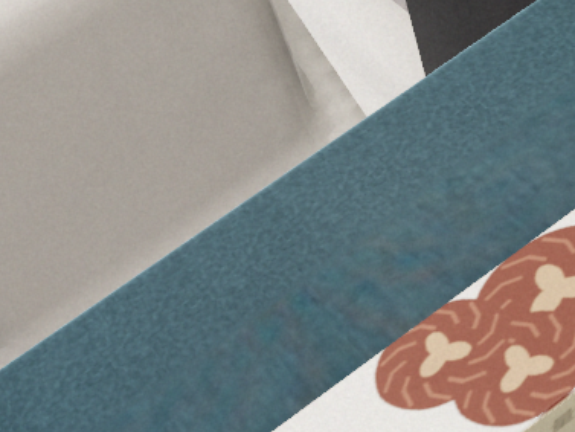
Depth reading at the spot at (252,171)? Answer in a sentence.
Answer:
The scene depth at the spot at (252,171) is 56.5 centimeters.
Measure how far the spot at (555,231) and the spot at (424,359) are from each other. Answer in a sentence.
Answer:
The distance from the spot at (555,231) to the spot at (424,359) is 4.8 centimeters.
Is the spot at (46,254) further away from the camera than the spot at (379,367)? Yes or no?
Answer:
Yes
